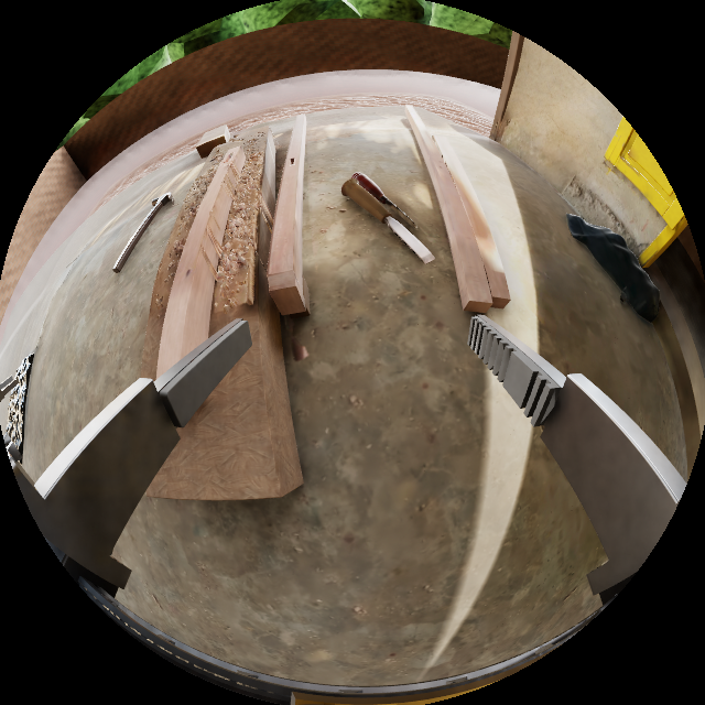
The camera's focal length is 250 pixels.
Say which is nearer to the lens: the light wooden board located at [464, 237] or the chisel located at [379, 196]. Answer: The light wooden board
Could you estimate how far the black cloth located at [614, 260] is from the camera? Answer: 31.8 cm
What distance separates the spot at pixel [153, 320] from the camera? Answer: 23.8 cm
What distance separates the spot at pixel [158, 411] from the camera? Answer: 4.7 cm
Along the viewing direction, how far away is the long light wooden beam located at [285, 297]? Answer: 26.2 cm
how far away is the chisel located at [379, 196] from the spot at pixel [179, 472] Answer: 51.0 cm
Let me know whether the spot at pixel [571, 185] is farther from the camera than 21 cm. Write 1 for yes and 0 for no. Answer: 1
